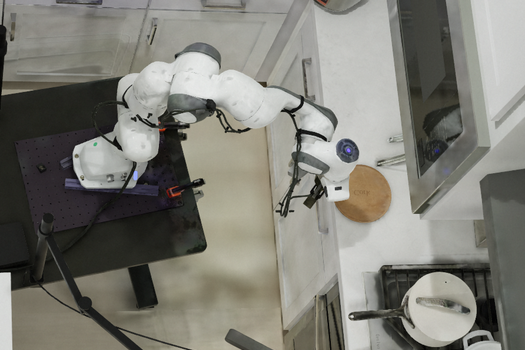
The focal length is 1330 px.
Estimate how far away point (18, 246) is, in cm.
386.7
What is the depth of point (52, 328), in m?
4.601
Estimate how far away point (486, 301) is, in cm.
396.8
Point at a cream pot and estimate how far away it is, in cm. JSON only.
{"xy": [419, 336], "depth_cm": 377.3}
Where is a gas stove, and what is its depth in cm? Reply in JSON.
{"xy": [395, 272], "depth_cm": 389.9}
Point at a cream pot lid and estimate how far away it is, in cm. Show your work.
Location: (449, 295)
Endpoints: (426, 274), (458, 338)
Span in the image = sqrt((458 - 426)**2 + (338 - 274)**2) = 72 px
Real span ~ 20.3 cm
Distance = focal length * real span / span in the image = 1330 * 20.3 / 72 = 375.0 cm
